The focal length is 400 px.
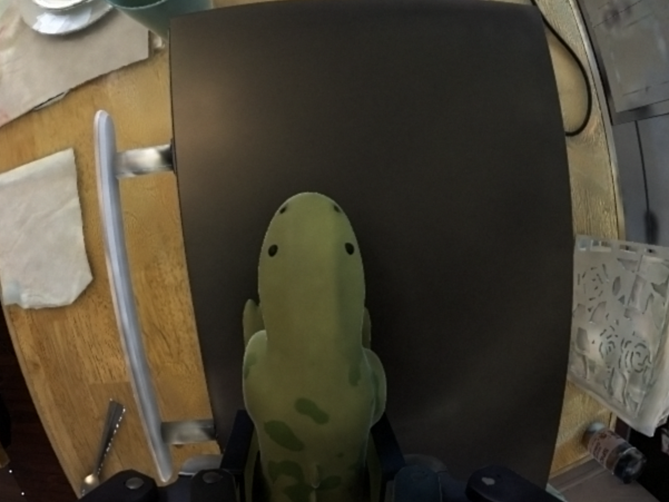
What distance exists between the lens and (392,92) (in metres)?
0.174

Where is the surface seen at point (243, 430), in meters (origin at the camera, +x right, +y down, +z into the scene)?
(-0.028, 0.056, 0.114)

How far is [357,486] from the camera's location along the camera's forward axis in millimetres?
101

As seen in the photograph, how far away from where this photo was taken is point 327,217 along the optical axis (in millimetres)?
111

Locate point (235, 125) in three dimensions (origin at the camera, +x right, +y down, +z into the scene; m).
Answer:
(-0.044, -0.057, 0.170)

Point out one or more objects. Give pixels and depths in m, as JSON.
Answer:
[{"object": "white napkin", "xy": [46, 229], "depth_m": 0.355}, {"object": "white patterned holder", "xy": [627, 327], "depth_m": 0.308}, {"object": "paper napkins", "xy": [663, 405], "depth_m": 0.251}]

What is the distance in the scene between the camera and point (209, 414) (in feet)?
1.306

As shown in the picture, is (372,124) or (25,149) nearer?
(372,124)

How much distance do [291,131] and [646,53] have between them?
1512mm

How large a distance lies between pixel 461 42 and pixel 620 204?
38.8 centimetres

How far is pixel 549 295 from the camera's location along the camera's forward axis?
0.633ft

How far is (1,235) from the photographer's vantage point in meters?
0.350

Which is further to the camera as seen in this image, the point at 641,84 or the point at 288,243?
the point at 641,84

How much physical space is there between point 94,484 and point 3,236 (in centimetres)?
33.3

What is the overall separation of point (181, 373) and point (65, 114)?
1.028 ft

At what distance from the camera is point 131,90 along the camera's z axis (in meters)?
0.349

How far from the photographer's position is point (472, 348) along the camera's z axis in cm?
19.2

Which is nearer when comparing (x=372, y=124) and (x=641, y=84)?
(x=372, y=124)
